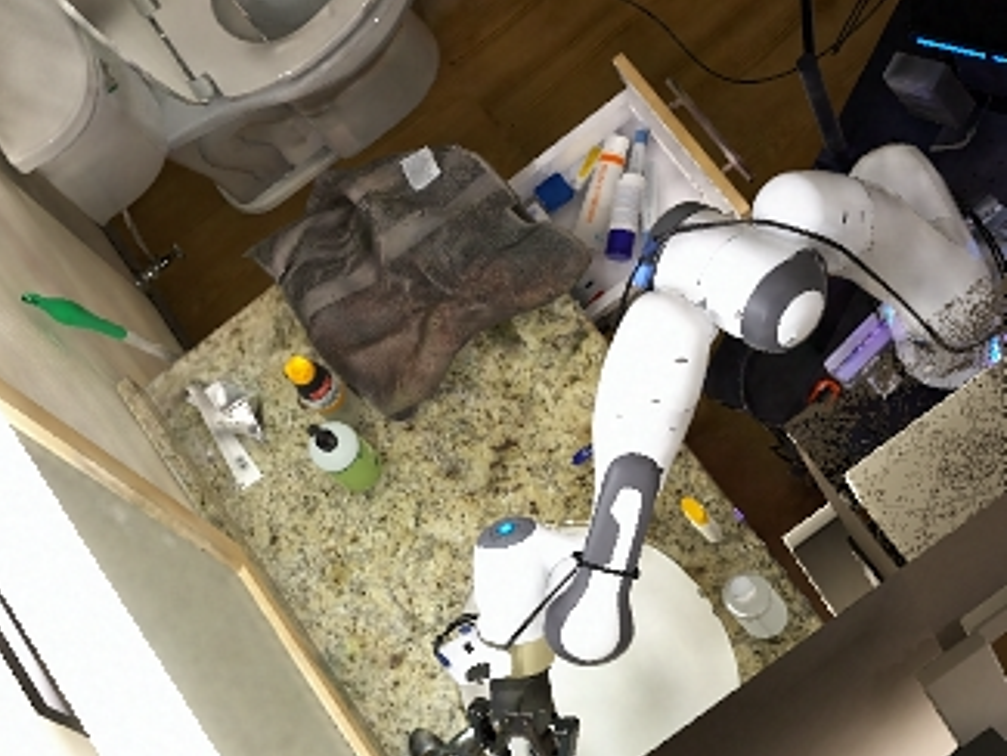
For the towel, the width is 0.34m.
Of the toilet lid at column 122, row 13 and the towel, the shallower in depth is the towel.
The z-distance from the camera to the drawer at column 695, row 184 is 3.52m.
